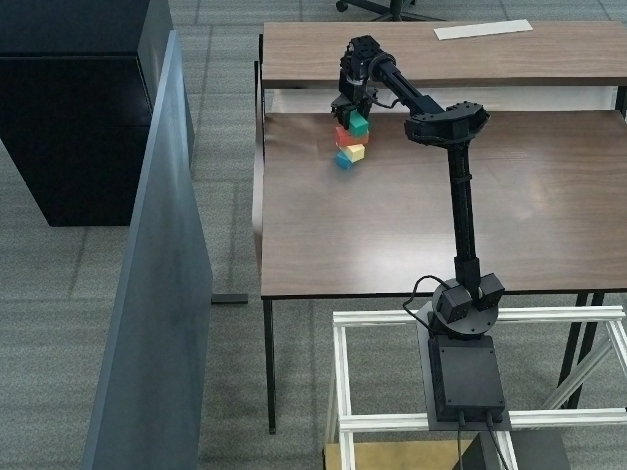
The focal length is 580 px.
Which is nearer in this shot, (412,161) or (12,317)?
(412,161)

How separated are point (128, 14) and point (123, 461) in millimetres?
1165

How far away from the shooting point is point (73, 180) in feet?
5.846

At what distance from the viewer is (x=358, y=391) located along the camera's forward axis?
1642 millimetres

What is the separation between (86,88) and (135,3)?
0.276 m

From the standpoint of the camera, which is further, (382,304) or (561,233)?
(382,304)

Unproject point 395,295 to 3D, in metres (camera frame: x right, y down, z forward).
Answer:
(0.144, 0.106, 1.008)

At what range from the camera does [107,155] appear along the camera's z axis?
67.08 inches

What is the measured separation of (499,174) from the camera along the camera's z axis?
1.176m

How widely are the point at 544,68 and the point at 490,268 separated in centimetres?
45.5

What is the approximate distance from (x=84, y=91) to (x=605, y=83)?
4.088ft

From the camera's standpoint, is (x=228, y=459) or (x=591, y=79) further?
(x=228, y=459)

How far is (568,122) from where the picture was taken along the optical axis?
1.273 metres

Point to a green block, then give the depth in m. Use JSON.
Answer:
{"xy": [357, 125], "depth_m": 1.080}

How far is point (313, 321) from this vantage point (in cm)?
177.7

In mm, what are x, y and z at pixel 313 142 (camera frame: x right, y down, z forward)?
(1, -195, 1223)

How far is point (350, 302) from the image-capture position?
5.970 feet

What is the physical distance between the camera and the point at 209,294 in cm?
172.8
